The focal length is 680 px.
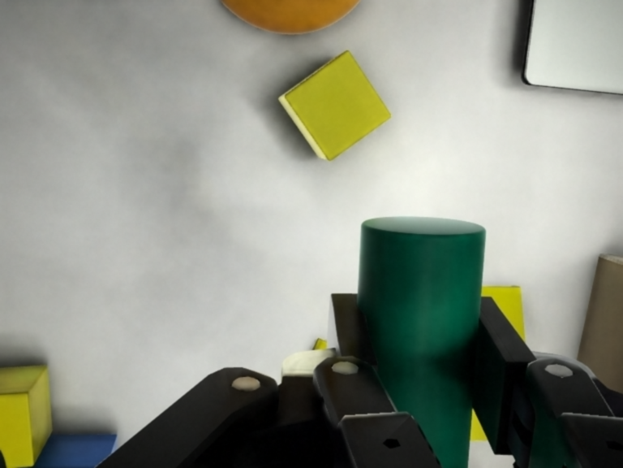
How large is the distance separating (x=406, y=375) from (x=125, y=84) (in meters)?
0.177

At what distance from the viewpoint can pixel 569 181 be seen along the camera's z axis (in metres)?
0.300

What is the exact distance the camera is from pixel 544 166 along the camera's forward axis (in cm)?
29.7

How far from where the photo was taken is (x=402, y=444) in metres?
0.097

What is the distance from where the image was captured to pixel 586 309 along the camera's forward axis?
31.1 centimetres

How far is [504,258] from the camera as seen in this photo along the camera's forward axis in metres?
0.302

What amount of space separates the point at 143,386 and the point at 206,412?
0.191 meters

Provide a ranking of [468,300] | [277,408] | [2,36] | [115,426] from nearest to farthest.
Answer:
[277,408] < [468,300] < [2,36] < [115,426]

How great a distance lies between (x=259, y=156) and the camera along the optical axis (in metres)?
0.281

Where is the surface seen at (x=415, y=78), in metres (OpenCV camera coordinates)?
(0.043, -0.065, 0.284)

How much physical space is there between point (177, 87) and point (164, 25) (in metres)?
0.024

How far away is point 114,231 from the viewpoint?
27.8 centimetres

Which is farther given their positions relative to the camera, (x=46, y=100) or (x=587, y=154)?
(x=587, y=154)

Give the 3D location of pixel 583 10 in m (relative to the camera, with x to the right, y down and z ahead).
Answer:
(0.107, -0.088, 0.268)

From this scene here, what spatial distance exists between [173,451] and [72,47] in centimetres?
20.8

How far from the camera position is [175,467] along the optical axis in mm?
97

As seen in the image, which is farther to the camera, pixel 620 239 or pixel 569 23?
pixel 620 239
